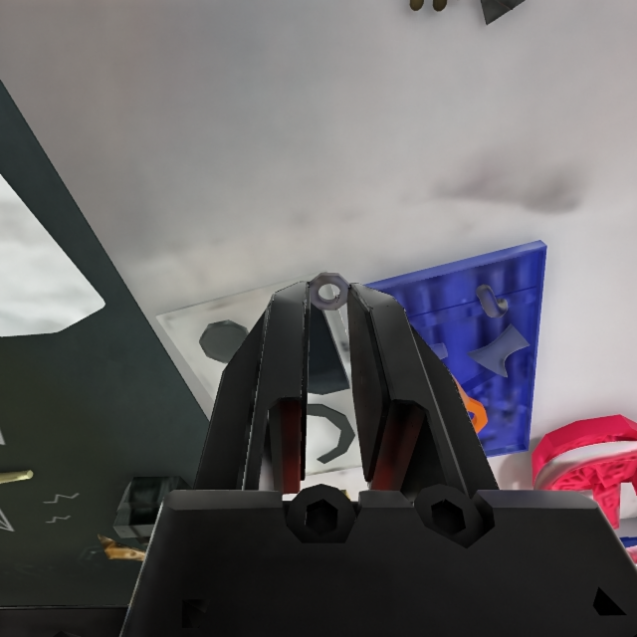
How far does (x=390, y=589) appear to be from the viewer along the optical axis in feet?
0.079

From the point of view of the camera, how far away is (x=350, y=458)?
8.45 inches

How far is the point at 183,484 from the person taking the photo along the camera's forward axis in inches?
8.90

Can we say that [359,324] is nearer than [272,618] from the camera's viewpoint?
No

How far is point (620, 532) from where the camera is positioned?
0.264 meters

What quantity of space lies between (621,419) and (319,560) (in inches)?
9.33

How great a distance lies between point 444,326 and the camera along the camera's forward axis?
15.9cm

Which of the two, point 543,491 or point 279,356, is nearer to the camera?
point 543,491

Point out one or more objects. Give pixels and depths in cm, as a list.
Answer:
- small curved hook (493, 307): 14.2 cm
- washer (323, 303): 10.8 cm
- blue-grey flared block (493, 361): 15.3 cm

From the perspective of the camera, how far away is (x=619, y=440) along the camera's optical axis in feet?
0.633

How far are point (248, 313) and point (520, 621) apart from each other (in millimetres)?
137

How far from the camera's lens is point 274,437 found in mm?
61

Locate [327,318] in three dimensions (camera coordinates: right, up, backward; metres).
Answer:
(0.004, 0.000, -0.155)

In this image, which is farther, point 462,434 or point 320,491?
point 462,434

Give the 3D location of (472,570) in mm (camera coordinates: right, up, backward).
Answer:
(10, -17, -25)

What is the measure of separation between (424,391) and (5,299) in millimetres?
166

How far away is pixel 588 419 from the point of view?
201mm
